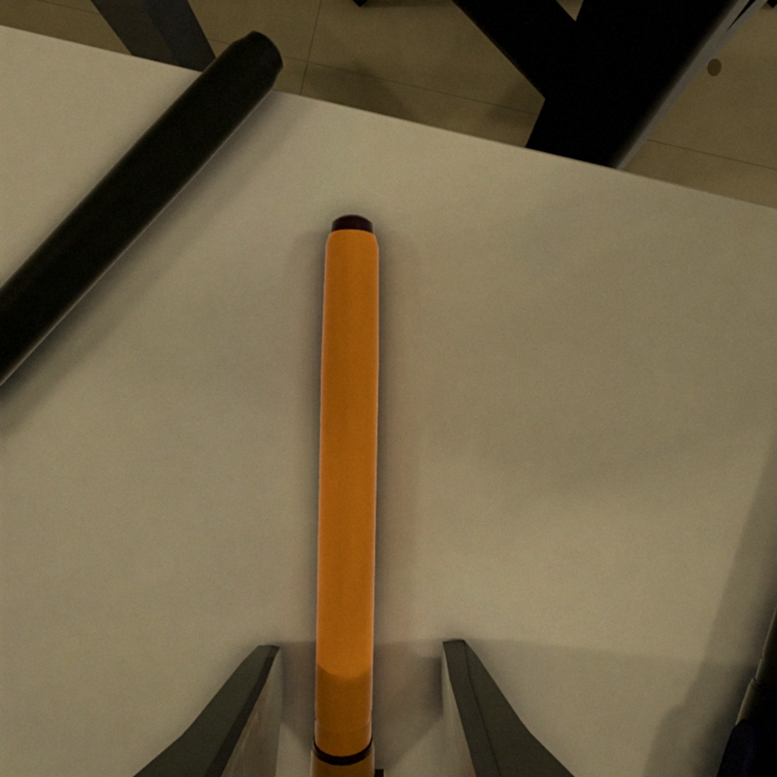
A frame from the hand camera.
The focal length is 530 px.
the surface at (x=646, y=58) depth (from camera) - 33.8 cm
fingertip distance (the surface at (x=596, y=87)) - 42.2 cm
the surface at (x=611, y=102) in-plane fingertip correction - 16.5 cm right; 26.1 cm up
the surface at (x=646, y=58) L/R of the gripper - Right
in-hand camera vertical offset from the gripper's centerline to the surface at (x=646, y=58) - 26.7 cm up
